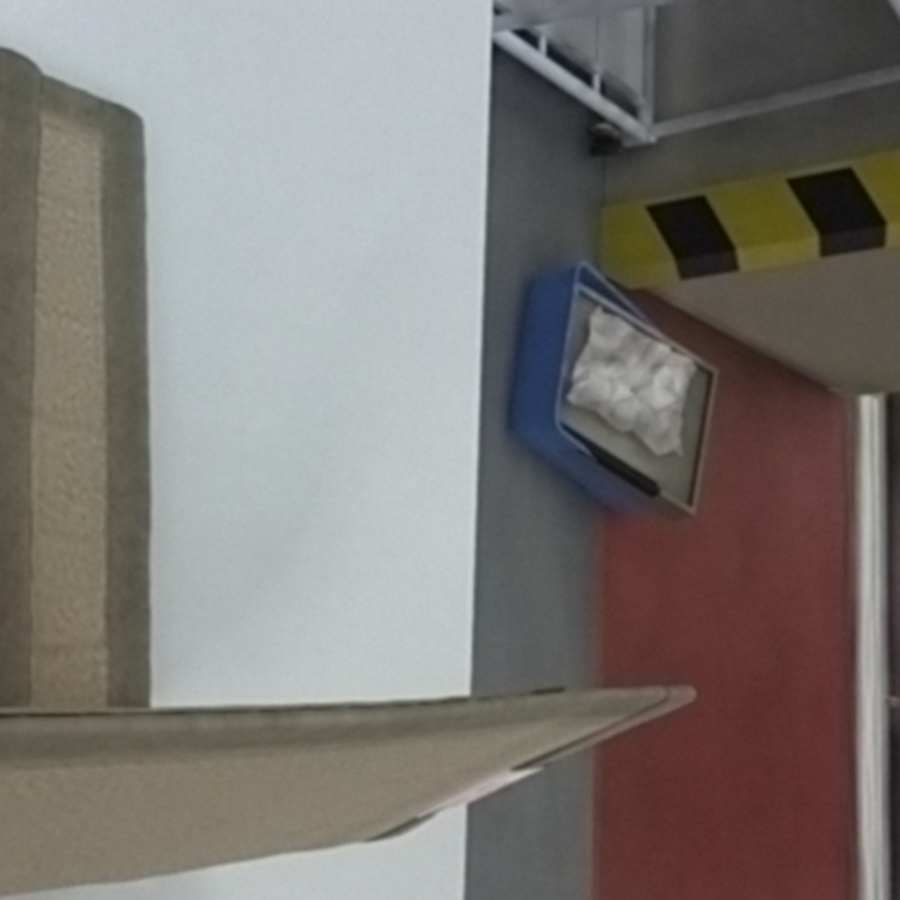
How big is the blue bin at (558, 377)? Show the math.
Real size ≈ 23.6 cm
Edge pixels: (596, 495), (627, 300)
Size in pixels = sqrt((627 - 596)^2 + (495 - 300)^2) = 197 px
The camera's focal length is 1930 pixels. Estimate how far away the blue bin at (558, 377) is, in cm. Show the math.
Depth = focal length * real size / size in pixels = 1930 * 23.6 / 197 = 231.2 cm
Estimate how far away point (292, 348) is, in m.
0.564
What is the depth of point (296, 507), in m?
0.560
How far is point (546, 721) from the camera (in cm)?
37.0
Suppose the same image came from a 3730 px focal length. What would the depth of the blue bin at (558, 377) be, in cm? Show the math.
Depth = focal length * real size / size in pixels = 3730 * 23.6 / 197 = 446.8 cm
